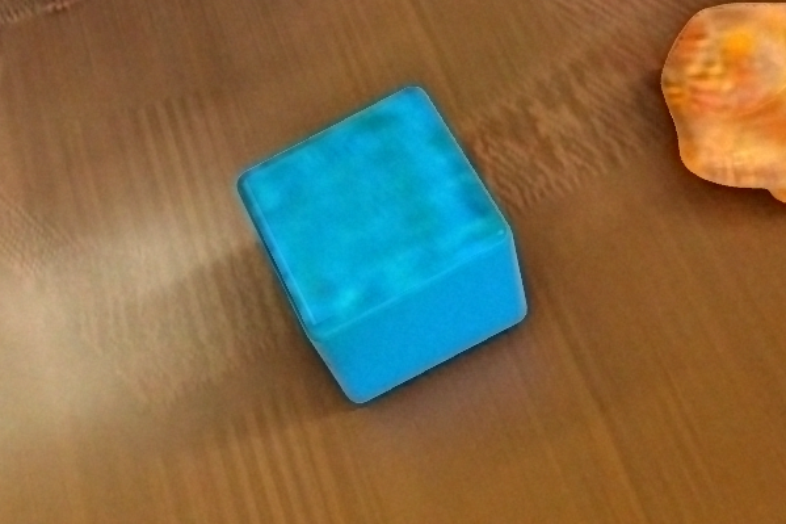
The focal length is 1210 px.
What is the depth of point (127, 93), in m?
0.219
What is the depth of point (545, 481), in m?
0.169
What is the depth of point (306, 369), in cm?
18.5
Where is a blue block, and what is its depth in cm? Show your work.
Position in the image: (357, 217)
Edges: (329, 128), (448, 358)
Span in the image = √((448 - 329)² + (358 - 128)²) = 259 px
True span ≈ 3.8 cm
Depth = focal length · true span / span in the image = 1210 · 3.8 / 259 = 17.8 cm
